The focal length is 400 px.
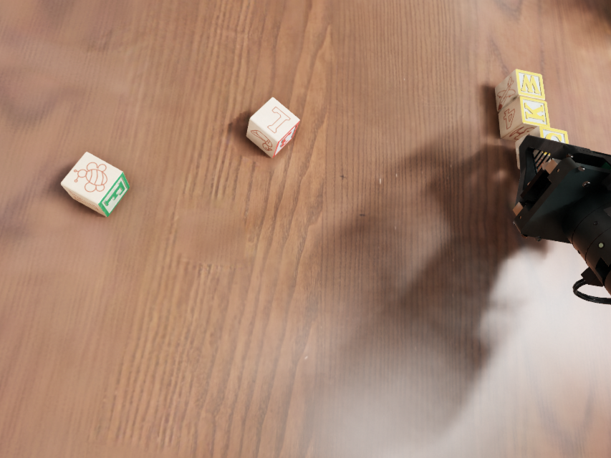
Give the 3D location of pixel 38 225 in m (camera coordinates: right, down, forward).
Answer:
(-0.195, -0.003, 0.286)

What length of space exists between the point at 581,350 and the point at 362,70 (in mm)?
321

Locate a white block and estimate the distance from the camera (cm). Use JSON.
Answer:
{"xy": [273, 126], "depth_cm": 32.1}

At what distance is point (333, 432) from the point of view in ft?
0.966

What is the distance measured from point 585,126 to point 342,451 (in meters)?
0.411

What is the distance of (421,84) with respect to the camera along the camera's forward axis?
1.336ft

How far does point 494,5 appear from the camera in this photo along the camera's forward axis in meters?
0.465

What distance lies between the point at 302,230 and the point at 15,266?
0.211 meters

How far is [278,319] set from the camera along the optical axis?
1.010 feet

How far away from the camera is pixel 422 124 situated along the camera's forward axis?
39.3 cm

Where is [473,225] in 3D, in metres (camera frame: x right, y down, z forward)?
(0.152, -0.003, 0.374)

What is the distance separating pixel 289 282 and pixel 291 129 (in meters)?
0.123

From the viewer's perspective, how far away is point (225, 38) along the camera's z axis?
36.9cm

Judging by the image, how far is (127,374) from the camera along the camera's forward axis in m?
0.273

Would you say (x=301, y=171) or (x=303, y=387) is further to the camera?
(x=301, y=171)

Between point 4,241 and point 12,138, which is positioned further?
point 12,138

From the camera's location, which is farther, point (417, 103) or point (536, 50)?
point (536, 50)

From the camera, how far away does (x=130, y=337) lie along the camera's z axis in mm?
280
